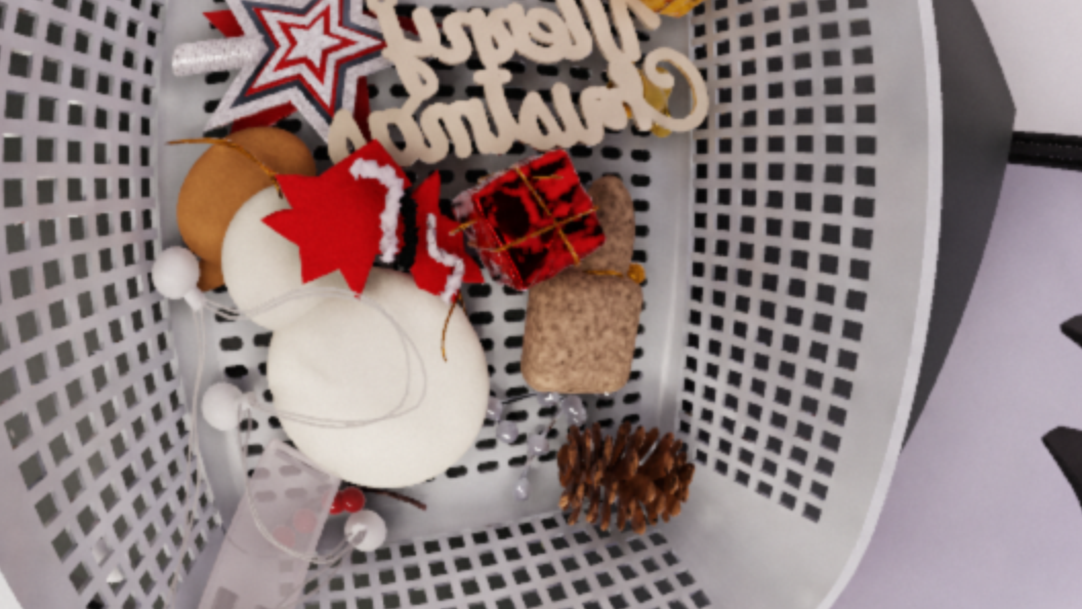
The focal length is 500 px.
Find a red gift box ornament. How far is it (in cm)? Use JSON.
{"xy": [515, 216], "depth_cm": 14.0}
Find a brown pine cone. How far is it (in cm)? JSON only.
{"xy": [673, 480], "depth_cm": 17.8}
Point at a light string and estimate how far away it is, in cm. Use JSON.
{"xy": [222, 411], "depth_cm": 14.0}
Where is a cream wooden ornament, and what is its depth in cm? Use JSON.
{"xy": [621, 72], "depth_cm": 15.5}
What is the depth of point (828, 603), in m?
0.16
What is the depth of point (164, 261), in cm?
11.8
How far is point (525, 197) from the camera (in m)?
0.14
